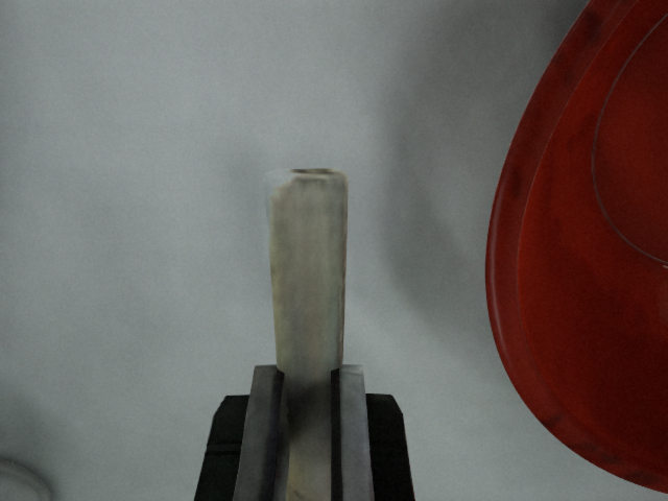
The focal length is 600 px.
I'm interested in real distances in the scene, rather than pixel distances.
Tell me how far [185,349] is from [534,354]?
0.391 ft

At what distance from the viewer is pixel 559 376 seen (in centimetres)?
14.1

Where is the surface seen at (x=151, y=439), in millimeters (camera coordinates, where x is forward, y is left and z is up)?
(227, 69, -72)

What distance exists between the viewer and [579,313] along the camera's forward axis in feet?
0.525

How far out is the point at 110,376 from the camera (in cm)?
21.0

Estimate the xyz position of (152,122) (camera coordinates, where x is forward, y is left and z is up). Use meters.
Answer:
(0.160, 0.048, 0.034)

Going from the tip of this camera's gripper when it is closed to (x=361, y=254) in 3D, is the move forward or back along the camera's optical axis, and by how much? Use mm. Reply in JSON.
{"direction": "forward", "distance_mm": 54}

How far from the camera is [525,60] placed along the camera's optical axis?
0.149 metres

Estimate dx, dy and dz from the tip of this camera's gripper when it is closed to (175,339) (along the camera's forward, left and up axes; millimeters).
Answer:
(73, 48, 1)

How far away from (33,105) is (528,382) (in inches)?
5.58

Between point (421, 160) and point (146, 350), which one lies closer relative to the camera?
point (421, 160)

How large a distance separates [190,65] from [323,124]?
0.037m

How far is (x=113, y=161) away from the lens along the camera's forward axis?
0.545 ft

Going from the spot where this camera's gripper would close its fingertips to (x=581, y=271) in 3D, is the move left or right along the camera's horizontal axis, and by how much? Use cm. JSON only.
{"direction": "right", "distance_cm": 7.3}

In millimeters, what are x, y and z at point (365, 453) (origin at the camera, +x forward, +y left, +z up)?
(100, -5, -34)

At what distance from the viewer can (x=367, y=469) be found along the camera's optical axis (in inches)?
3.85

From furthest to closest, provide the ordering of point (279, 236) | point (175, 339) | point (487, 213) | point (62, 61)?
point (175, 339) → point (487, 213) → point (62, 61) → point (279, 236)

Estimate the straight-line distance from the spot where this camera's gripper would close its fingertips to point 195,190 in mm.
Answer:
73

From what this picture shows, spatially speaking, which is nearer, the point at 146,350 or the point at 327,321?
the point at 327,321

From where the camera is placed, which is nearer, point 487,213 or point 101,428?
point 487,213

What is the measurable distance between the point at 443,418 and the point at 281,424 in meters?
0.123

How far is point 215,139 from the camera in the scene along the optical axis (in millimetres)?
162

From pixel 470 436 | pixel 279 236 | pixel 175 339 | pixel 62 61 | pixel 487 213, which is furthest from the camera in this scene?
pixel 470 436

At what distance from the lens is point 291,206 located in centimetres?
9.6

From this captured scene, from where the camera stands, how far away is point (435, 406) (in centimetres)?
21.4

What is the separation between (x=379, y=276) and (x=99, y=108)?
92 millimetres

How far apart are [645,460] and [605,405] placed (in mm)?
15
